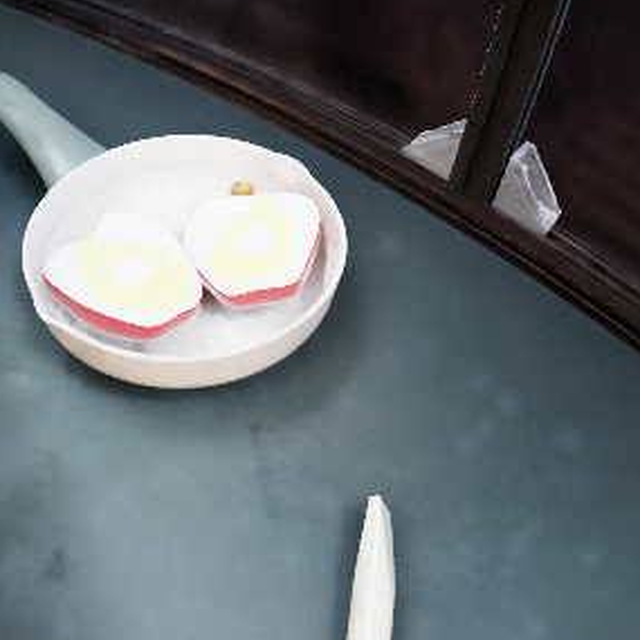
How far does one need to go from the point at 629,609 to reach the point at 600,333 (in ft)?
0.394

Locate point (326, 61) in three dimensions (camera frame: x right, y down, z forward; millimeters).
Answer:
(6, -131, 319)

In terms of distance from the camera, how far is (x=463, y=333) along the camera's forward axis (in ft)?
0.856

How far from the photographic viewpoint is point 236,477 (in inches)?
8.21

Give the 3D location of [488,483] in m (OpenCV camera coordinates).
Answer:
(0.060, 0.056, 0.221)

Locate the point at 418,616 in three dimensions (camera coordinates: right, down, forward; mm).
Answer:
(33, 90, 188)

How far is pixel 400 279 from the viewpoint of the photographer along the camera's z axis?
0.274m

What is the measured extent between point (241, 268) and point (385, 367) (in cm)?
6.4

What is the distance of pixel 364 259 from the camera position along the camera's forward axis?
0.913ft

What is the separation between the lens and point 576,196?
0.280 m

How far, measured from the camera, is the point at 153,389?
0.735ft

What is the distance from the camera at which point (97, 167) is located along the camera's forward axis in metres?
0.252

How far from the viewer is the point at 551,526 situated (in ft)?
0.702

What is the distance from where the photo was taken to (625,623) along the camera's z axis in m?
0.195
